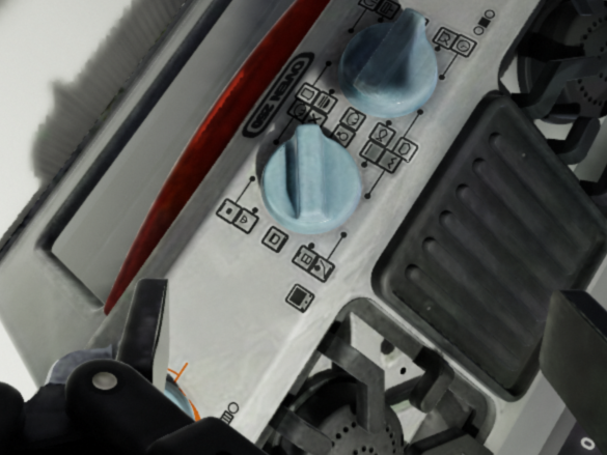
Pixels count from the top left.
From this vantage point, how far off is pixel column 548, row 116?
It's 14.8 inches away.
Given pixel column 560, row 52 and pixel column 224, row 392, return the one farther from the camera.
Pixel column 560, row 52 is the more distant one.
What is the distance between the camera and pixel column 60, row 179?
It's about 22.6 inches away.
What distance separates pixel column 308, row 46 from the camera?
12.6 inches, roughly.
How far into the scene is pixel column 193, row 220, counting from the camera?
Approximately 11.8 inches.
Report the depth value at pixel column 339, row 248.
11.3 inches from the camera.
